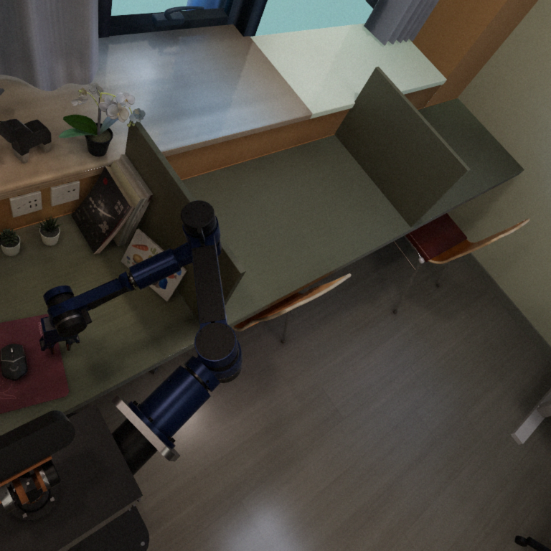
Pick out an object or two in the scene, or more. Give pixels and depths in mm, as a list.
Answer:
- black book [97, 227]: 1559 mm
- dark grey computer mouse [11, 356]: 1309 mm
- white orchid [91, 129]: 1452 mm
- cream book [130, 186]: 1479 mm
- thick book [128, 164]: 1504 mm

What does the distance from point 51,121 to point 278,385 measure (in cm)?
152.9

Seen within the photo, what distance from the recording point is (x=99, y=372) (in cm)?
140.2

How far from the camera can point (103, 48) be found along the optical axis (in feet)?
5.844

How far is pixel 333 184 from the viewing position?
217.0 centimetres

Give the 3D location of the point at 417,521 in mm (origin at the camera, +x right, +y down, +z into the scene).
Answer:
(679, 1172, 2289)

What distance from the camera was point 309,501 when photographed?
2.156m

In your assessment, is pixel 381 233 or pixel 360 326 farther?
pixel 360 326

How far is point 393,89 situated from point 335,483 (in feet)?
5.830

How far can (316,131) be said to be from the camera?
2209 millimetres

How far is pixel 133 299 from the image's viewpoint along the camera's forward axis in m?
1.552

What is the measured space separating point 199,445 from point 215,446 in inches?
2.80

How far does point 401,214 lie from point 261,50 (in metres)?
0.969

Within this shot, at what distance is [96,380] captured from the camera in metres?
1.388

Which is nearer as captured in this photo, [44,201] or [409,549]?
[44,201]

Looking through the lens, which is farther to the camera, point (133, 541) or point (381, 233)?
point (381, 233)

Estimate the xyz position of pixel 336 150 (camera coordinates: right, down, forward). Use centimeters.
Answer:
(29.4, -59.9, 229.6)

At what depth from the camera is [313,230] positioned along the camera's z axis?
1.984 m
